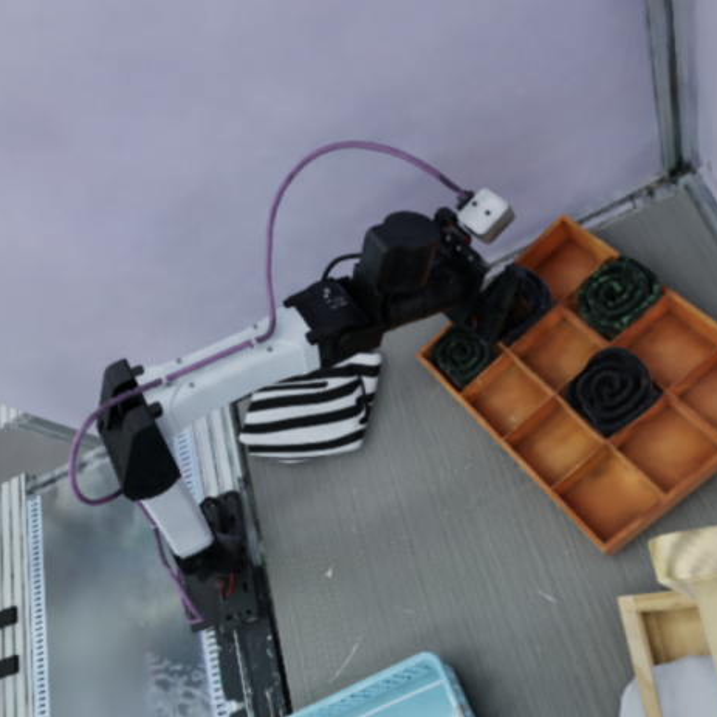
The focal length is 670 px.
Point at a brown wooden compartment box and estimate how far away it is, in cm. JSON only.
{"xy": [607, 482], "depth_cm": 79.2}
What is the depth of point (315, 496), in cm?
100.1
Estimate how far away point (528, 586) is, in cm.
81.2
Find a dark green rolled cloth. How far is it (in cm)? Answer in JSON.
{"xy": [614, 293], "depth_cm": 81.1}
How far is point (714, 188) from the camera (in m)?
0.839
